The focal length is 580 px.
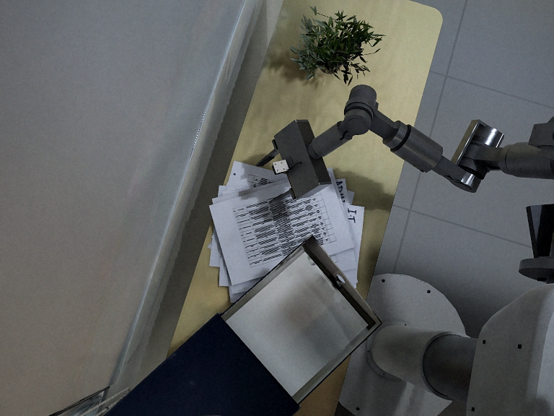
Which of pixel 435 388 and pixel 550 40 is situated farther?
pixel 550 40

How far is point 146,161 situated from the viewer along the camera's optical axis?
1006 millimetres

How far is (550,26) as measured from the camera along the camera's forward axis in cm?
247.8

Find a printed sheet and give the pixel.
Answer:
(227, 198)

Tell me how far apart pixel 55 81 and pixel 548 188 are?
2.213 metres

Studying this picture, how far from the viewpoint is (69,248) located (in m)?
0.761

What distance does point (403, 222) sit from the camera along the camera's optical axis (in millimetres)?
2310

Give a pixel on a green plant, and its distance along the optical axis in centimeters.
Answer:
(326, 61), 145.2 centimeters

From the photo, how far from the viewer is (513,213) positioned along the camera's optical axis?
2330 millimetres

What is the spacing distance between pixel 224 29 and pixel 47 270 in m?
0.798

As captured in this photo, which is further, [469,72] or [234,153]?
[469,72]

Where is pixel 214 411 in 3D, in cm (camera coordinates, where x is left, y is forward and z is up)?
(12.9, 119.3, -42.0)

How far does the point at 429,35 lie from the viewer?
64.27 inches

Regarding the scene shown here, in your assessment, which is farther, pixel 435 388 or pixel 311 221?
pixel 311 221

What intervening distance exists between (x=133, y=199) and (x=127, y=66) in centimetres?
29.0

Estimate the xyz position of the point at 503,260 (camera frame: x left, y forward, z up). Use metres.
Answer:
(-0.902, 2.296, -0.208)

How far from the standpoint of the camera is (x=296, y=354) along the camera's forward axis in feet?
4.130

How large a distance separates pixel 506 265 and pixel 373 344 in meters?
0.738

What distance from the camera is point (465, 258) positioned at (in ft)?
7.521
